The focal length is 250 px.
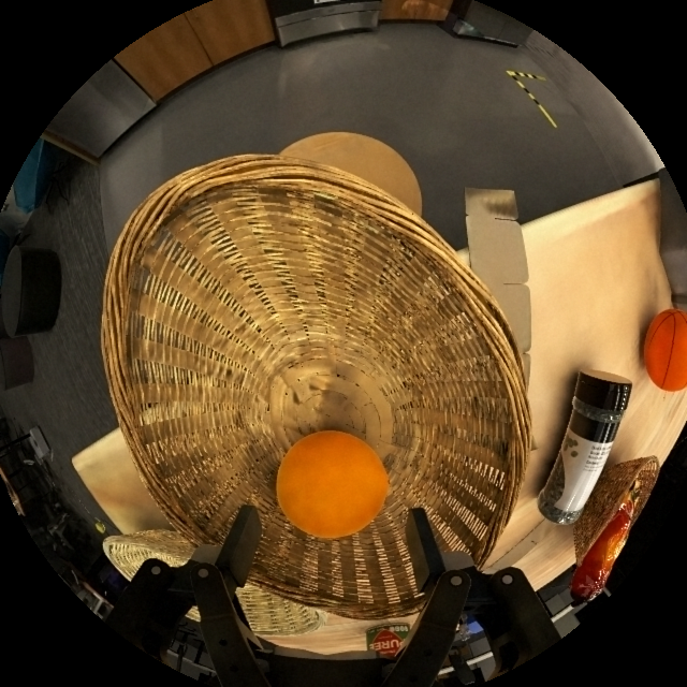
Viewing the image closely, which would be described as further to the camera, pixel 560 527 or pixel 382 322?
pixel 560 527

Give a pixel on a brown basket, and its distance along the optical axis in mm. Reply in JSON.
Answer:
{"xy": [371, 421], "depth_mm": 135}

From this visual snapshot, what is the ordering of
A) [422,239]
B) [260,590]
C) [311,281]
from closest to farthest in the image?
[422,239] < [311,281] < [260,590]

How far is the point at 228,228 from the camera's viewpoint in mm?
78

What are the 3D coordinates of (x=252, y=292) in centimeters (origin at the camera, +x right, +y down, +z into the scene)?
(-4.0, -2.2, 10.5)

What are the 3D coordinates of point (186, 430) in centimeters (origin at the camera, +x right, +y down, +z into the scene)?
(-8.0, 4.4, 10.6)

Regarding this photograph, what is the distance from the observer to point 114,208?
39.47 inches

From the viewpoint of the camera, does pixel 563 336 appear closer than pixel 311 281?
No

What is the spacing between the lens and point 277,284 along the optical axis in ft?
0.34

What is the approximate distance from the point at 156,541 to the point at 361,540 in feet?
0.53

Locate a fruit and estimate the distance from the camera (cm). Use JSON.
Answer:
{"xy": [319, 487], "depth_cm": 9.2}

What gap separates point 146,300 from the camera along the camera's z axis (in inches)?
3.04

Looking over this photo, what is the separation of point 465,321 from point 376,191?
2.25 inches

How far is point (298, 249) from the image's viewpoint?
92mm

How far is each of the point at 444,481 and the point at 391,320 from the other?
0.10 metres

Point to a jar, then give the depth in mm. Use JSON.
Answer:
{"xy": [568, 491], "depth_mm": 115}

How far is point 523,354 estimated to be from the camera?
13.6 centimetres

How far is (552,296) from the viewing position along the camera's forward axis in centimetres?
13.2

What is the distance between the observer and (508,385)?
0.08 m

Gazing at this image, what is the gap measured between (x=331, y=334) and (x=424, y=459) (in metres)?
0.09
